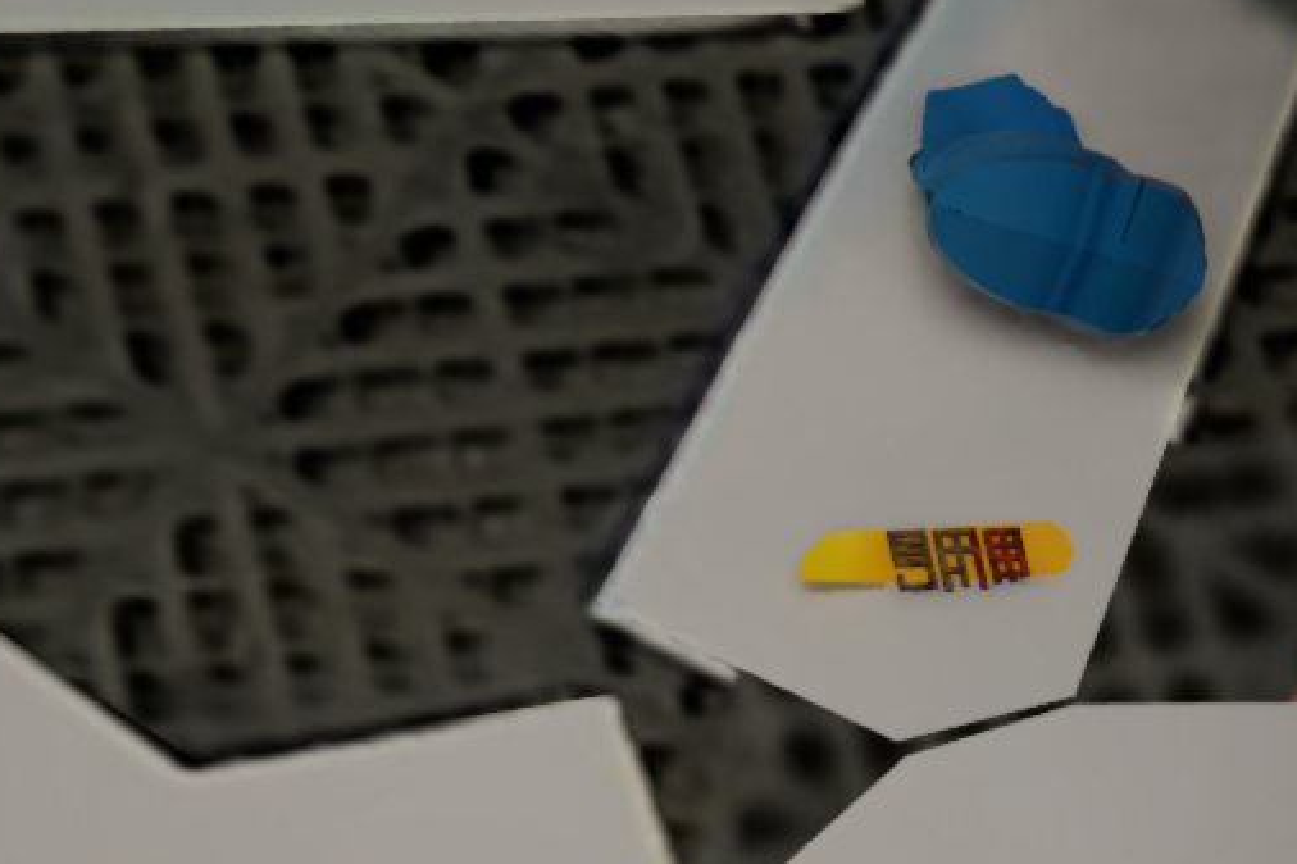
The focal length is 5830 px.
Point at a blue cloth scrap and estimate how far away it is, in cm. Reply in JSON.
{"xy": [1054, 208], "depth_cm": 230.6}
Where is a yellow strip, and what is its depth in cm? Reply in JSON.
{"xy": [970, 557], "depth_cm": 228.9}
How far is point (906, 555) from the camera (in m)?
2.282
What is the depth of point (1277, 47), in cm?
244.3
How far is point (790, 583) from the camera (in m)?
2.270
